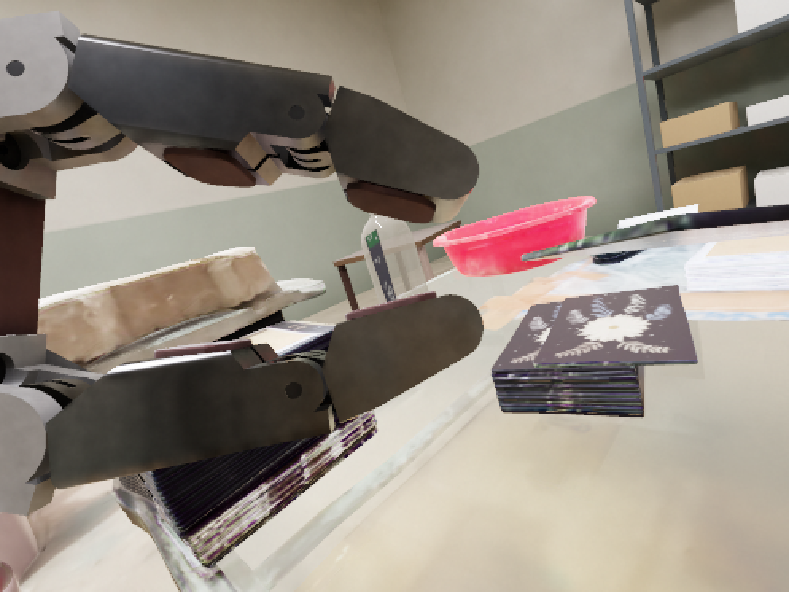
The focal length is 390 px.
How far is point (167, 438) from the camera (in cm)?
11.0
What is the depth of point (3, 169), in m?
0.13
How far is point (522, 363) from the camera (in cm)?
35.5
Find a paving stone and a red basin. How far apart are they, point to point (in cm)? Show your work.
Paving stone: at (147, 306), depth ≈ 35.8 cm
Red basin: at (540, 223), depth ≈ 80.5 cm
Gap across the image ≈ 49.9 cm
Depth gap = 80.5 − 35.8 = 44.7 cm
Distance = √(gap across the image² + depth gap²) = √(49.9² + 44.7²) = 67.0 cm
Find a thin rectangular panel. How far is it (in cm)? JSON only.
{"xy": [727, 220], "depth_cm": 8.7}
